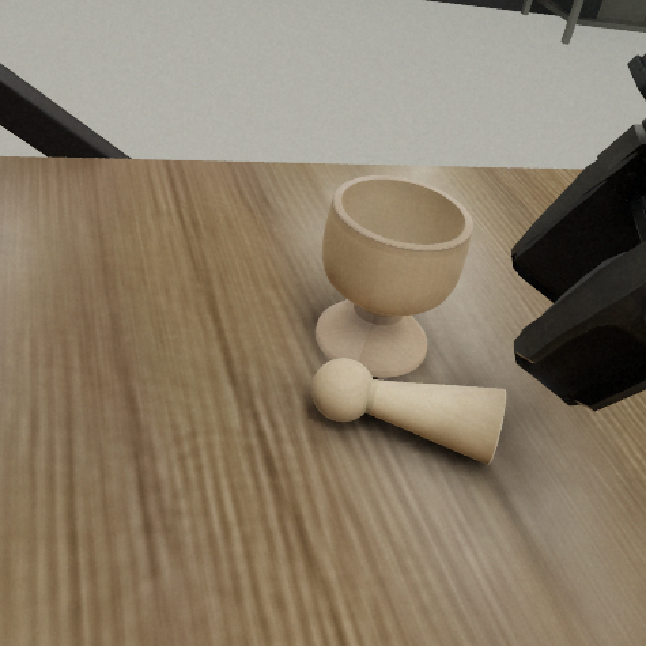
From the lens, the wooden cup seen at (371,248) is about 0.232 meters away.
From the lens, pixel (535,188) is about 0.410 meters away.
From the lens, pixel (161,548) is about 0.201 meters away.
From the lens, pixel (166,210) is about 0.332 meters away.
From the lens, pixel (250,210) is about 0.344 meters away.
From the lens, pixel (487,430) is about 0.225 meters away.
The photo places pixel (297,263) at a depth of 0.316 meters.
